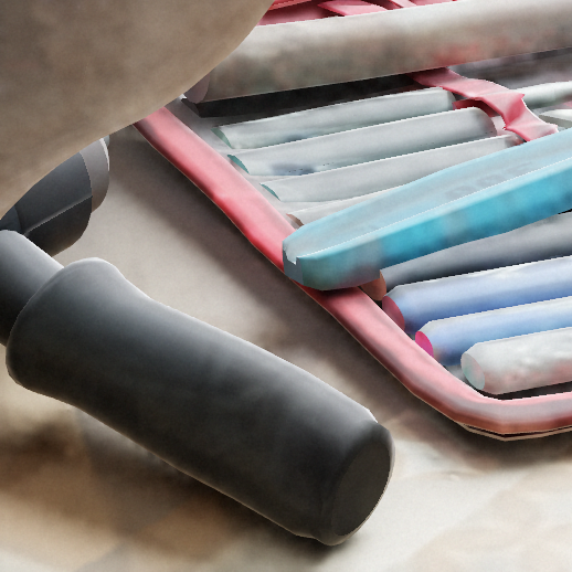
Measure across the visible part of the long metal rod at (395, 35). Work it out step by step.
Actual size: about 1.9 cm
Endpoints: (392, 10), (401, 73)
Size in the image = sqrt((401 - 392)^2 + (73 - 10)^2) = 64 px
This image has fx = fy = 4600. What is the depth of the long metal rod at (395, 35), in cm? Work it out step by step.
Depth = focal length * actual size / size in the image = 4600 * 1.9 / 64 = 136.6 cm
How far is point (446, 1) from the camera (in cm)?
145.3
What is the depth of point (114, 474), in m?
1.19
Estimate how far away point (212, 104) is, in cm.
136.7
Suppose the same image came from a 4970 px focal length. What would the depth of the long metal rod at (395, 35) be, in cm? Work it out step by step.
Depth = focal length * actual size / size in the image = 4970 * 1.9 / 64 = 147.5 cm
